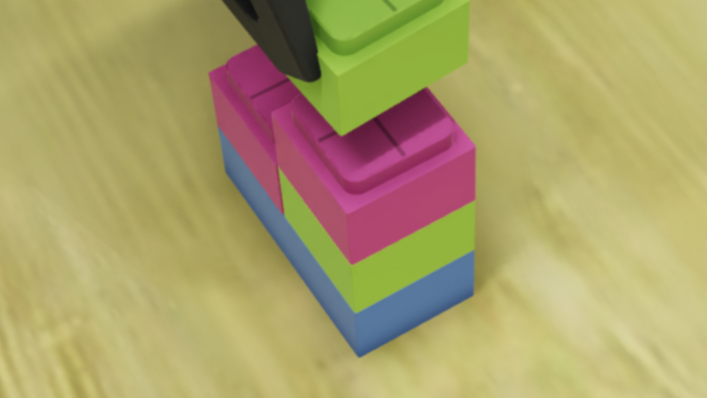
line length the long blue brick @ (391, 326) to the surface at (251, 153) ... 0.051 m
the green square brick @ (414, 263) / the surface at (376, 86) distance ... 0.061 m
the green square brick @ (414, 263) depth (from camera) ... 0.420 m
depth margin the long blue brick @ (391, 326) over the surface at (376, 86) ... 0.063 m
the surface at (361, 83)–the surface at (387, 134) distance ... 0.030 m
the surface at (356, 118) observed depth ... 0.375 m
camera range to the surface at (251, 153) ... 0.438 m
